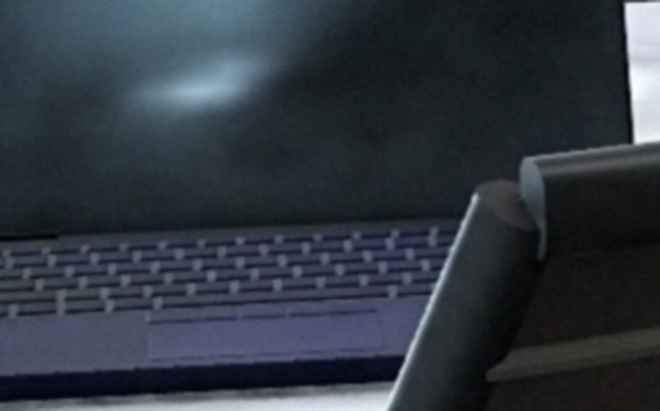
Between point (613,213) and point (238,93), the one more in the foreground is point (613,213).
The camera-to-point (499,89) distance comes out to 2.7 meters.
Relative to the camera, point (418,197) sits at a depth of 2.7 meters.
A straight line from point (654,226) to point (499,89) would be 1.1 meters long.
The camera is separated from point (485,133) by 2.7 meters.
